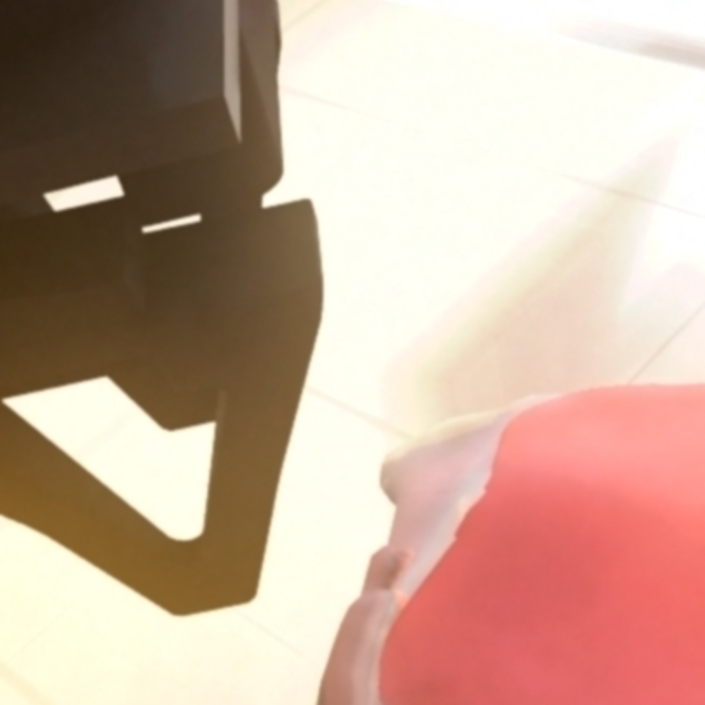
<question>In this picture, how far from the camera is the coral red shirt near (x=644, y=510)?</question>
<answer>35.7cm.</answer>
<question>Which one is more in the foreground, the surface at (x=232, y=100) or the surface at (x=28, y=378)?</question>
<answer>The surface at (x=232, y=100).</answer>
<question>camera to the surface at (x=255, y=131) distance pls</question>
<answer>17.1cm.</answer>
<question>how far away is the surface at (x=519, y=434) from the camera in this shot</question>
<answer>40.3cm.</answer>
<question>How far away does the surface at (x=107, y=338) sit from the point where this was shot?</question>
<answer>16.2cm.</answer>
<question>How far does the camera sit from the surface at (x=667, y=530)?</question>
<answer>34.9cm.</answer>
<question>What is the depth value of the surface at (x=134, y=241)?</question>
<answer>17.0cm.</answer>
